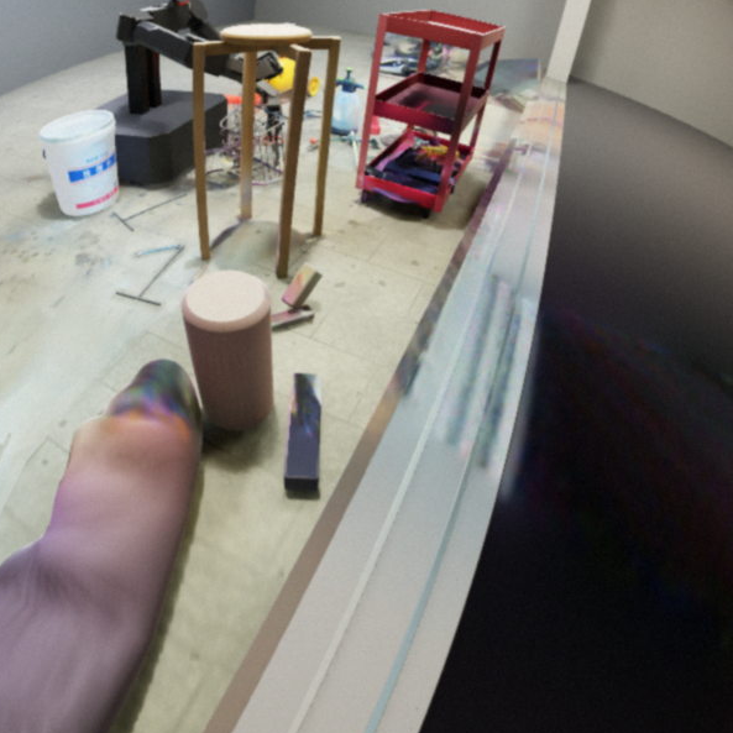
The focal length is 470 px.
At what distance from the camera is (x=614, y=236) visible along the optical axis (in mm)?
1605

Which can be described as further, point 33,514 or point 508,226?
point 508,226

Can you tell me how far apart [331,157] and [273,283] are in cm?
98.0

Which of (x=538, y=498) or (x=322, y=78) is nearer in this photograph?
(x=538, y=498)

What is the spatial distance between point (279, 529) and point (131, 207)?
4.504 feet

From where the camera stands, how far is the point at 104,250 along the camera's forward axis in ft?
4.559

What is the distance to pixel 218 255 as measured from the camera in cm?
143.6

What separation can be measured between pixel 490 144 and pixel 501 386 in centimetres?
200.1

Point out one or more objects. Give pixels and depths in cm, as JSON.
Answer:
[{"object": "wooden stool", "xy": [241, 36], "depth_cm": 89.4}, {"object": "wire basket", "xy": [225, 166], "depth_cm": 164.7}, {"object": "white printed bucket", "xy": [87, 167], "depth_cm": 137.7}, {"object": "red tool cart", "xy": [427, 105], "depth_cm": 162.4}]

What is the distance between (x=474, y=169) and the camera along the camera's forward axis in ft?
7.008

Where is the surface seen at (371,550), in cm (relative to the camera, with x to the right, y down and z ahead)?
(0.6, 30.7, 74.1)

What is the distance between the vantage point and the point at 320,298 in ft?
4.428

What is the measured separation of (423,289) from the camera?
1434 mm

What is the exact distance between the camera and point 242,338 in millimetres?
811

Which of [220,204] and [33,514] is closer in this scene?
[33,514]

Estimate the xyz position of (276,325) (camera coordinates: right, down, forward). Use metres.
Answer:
(-0.239, -0.106, 1.224)

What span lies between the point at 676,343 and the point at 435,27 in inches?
48.47

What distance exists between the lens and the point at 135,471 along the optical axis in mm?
720
